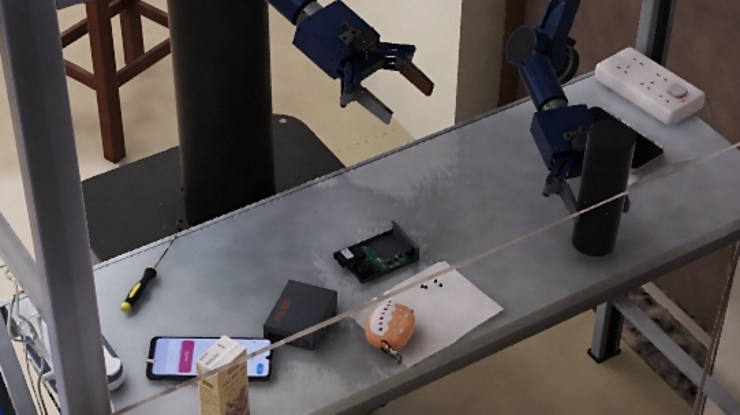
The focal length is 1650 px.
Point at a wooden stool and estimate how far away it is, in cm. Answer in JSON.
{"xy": [108, 74], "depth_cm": 344.2}
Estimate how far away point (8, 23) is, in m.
1.497
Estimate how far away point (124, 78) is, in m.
3.506
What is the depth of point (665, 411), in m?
3.103
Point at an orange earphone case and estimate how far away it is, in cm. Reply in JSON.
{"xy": [382, 322], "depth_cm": 220.5}
